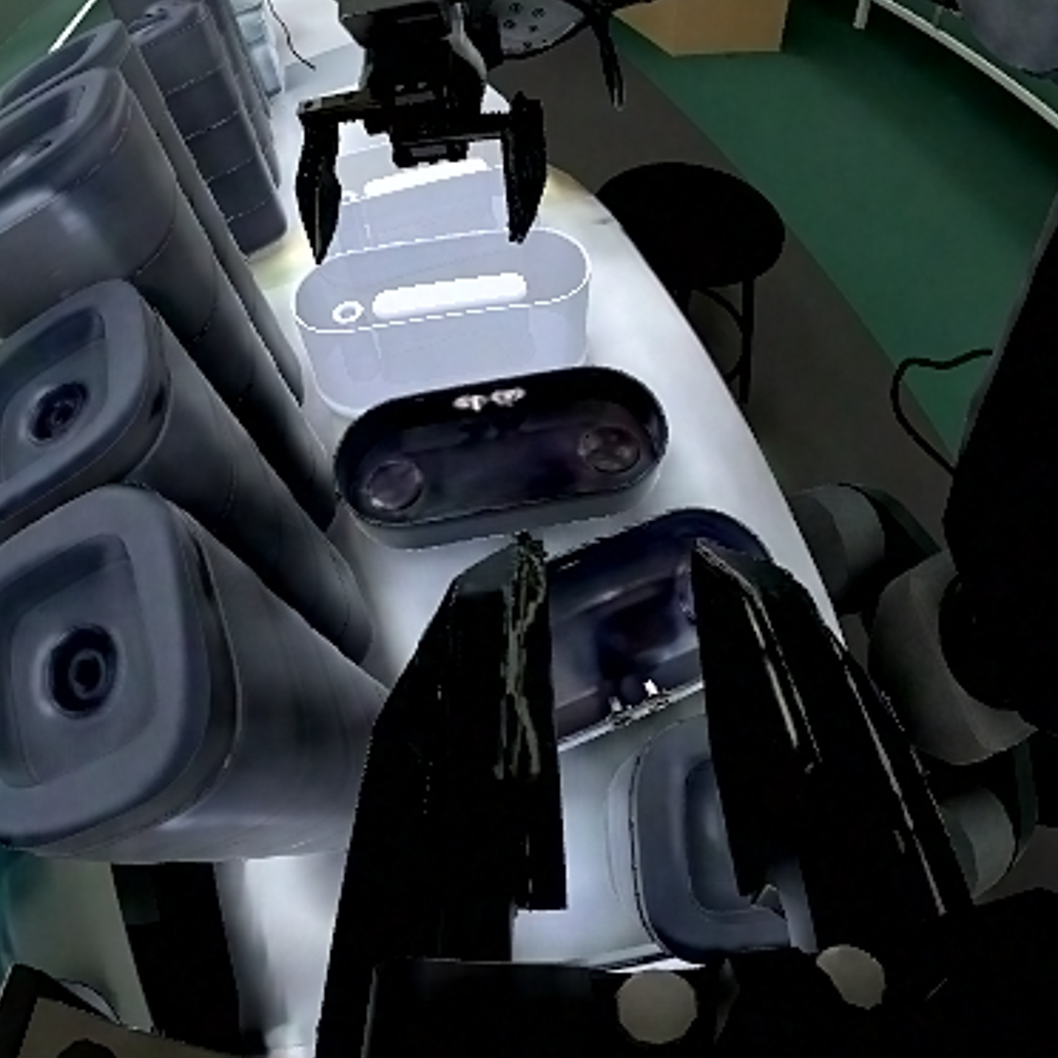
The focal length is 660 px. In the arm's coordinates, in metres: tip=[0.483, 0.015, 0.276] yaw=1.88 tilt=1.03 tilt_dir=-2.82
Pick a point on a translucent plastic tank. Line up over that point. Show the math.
Translucent plastic tank: at (408, 348)
Spot straight below the gripper: (582, 748)
Offset right in the picture ≈ -0.087 m
Offset up in the picture ≈ 0.197 m
Picture right, in the arm's axes = (cos(yaw), sin(yaw)) = (cos(1.88), sin(1.88)) = (-0.304, 0.953)
Picture up, in the arm's axes = (-sin(yaw), cos(yaw)) = (-0.953, -0.304)
Move = offset right · picture right + offset up · picture up = -0.087 · (-0.304, 0.953) + 0.197 · (-0.953, -0.304) = (-0.161, -0.143) m
Goal = tip + move = (0.483, 0.015) + (-0.161, -0.143) = (0.322, -0.128) m
Length of the move = √((-0.161)² + (-0.143)²) = 0.215 m
Already lined up (within 0.02 m)? 0.215 ≥ 0.02, so no
